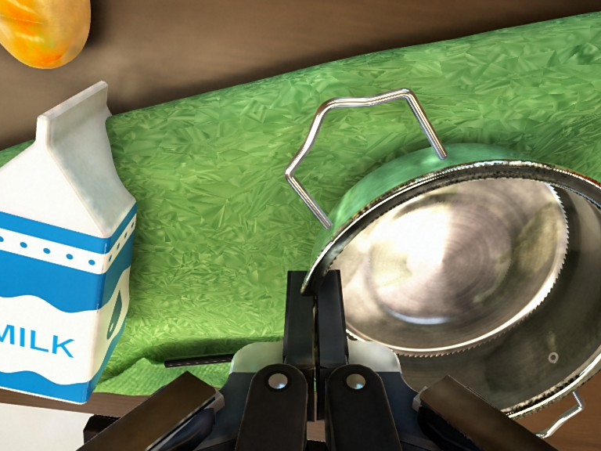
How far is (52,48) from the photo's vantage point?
0.399 feet

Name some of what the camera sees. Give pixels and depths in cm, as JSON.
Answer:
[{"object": "metal pot", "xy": [407, 247], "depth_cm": 14.7}]

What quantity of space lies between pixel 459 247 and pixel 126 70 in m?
0.124

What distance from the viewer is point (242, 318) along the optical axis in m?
0.191

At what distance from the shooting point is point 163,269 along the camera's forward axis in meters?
0.166

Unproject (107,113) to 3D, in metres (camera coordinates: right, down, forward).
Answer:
(-0.061, -0.036, 0.143)

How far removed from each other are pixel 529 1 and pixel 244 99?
90mm

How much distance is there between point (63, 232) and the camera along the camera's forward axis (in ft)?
0.404

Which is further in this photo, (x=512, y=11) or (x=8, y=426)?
(x=8, y=426)

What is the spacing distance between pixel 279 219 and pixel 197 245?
0.031 meters

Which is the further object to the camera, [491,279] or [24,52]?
[491,279]

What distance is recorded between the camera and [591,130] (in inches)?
4.99

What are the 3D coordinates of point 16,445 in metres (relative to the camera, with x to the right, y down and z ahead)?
(-0.935, 0.724, 1.481)

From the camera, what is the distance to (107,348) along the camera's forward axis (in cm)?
16.8

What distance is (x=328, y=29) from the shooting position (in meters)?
0.137

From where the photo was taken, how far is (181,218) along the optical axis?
5.88 inches

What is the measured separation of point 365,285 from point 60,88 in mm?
122
